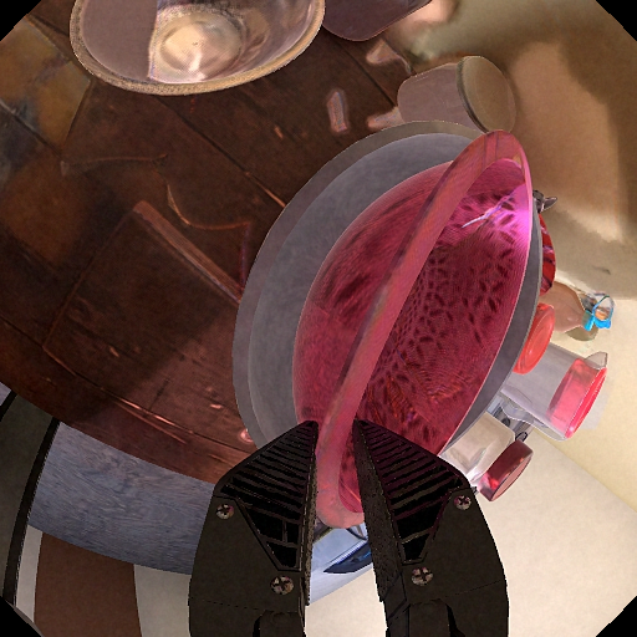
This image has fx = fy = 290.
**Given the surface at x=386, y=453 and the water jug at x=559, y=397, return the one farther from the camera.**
The water jug at x=559, y=397.

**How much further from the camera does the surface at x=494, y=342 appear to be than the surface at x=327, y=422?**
181 millimetres.

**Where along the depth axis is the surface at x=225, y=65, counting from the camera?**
181 millimetres.

